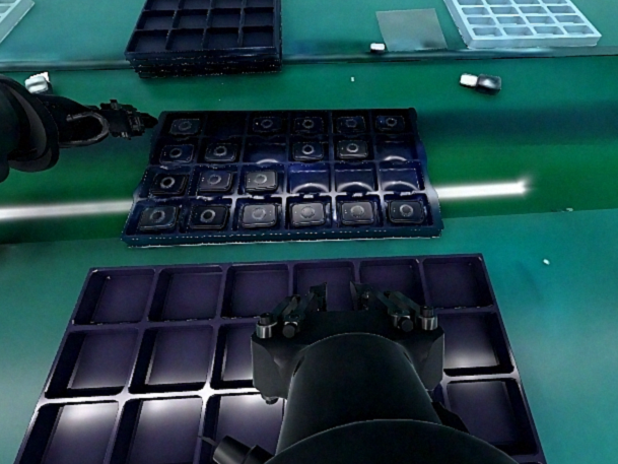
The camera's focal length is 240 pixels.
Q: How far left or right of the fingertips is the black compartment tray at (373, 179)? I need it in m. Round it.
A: right 0.06
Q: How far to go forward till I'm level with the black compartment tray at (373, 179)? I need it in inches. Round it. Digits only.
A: 6
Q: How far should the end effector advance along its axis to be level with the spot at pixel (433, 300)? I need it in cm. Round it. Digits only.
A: 3
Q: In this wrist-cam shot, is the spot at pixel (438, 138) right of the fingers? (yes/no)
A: yes
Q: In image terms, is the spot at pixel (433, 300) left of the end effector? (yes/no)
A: no
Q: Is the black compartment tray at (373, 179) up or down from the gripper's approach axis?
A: up
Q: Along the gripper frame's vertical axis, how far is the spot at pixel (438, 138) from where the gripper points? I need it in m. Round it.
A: up 0.21
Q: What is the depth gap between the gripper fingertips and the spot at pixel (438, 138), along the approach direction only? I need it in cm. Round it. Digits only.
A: 22
